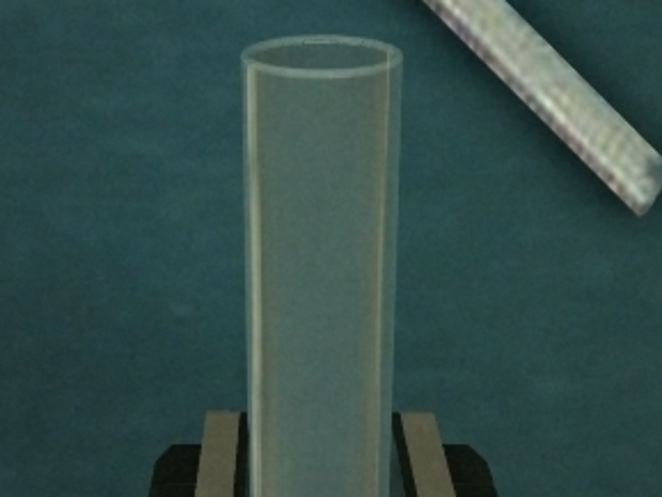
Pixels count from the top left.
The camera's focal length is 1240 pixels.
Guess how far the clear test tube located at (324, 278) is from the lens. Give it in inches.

I'd say 6.4in.

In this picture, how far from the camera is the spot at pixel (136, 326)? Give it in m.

About 0.353m.

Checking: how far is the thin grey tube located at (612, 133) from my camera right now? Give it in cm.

Depth: 30.6cm.

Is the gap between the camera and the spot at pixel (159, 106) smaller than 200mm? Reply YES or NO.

NO

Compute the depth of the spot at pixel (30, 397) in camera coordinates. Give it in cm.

It's 36.4cm away.

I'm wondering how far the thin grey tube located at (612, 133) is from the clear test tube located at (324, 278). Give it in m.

Roughly 0.163m in a straight line.

